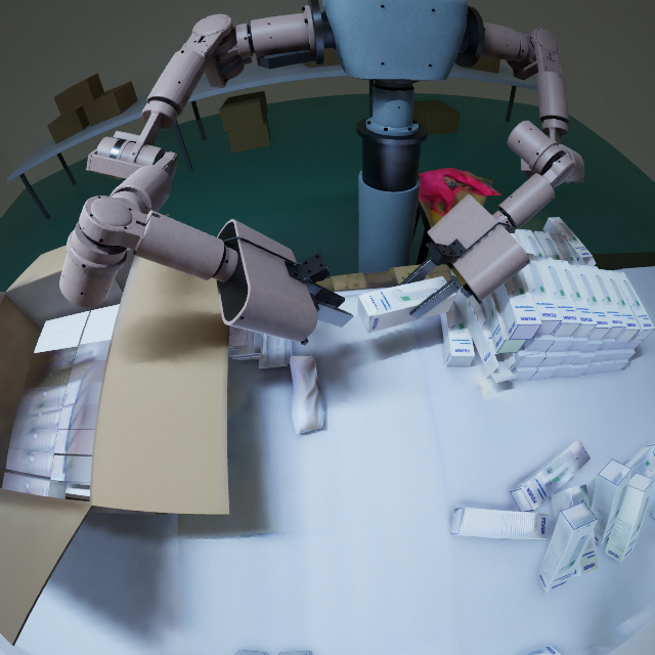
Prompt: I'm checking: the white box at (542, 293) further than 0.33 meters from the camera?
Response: Yes.

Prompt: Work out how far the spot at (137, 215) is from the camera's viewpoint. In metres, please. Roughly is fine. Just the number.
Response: 0.27

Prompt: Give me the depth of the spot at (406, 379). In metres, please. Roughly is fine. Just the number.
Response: 0.59

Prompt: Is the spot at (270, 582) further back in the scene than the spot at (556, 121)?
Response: No.

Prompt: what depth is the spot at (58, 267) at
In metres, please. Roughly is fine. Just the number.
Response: 0.51

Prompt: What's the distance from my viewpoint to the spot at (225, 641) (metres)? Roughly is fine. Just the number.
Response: 0.34

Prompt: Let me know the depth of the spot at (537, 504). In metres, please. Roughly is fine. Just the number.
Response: 0.40

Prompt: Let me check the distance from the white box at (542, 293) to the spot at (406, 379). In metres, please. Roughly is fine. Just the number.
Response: 0.29

